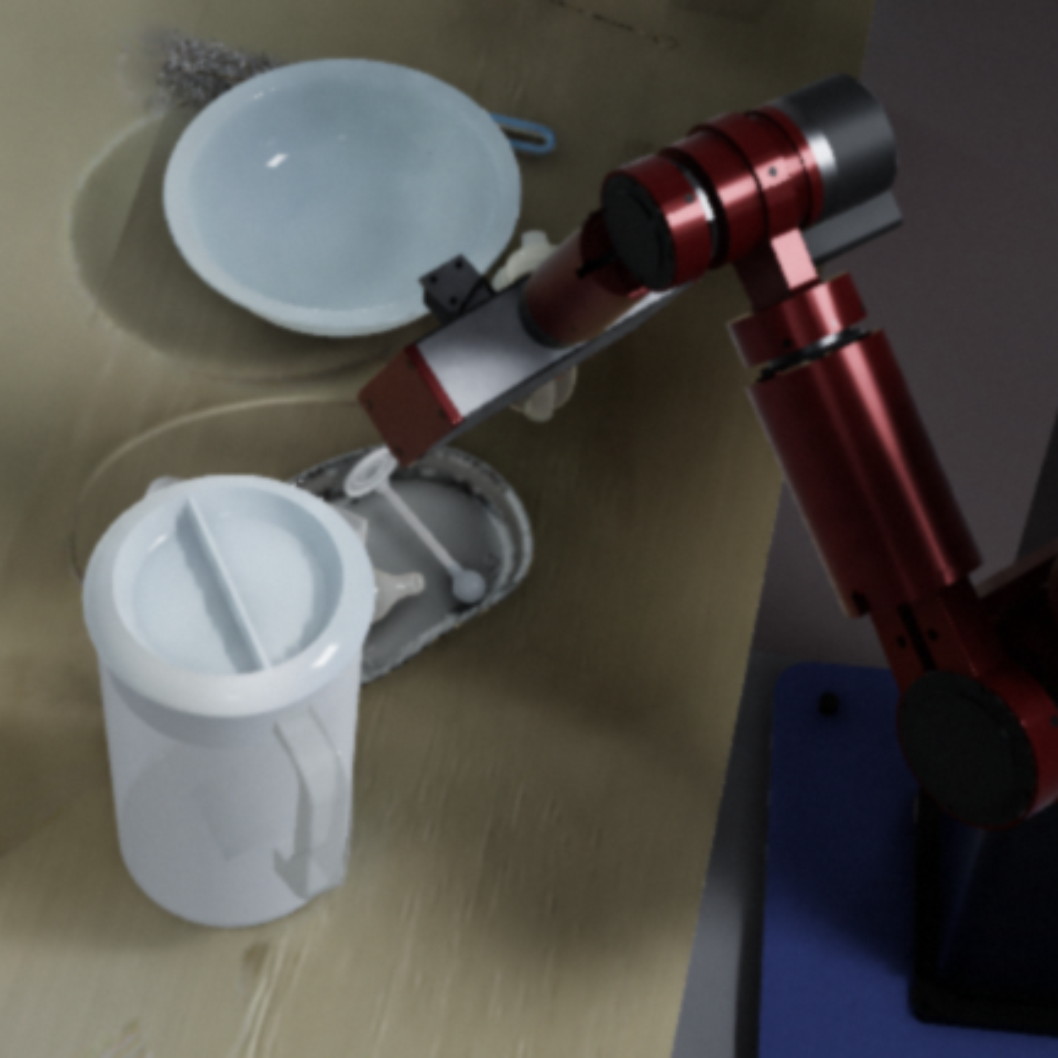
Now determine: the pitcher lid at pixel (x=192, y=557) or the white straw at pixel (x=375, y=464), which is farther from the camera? white straw
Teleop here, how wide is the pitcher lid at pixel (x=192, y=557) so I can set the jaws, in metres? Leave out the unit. 0.13
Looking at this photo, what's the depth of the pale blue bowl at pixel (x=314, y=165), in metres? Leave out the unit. 1.90
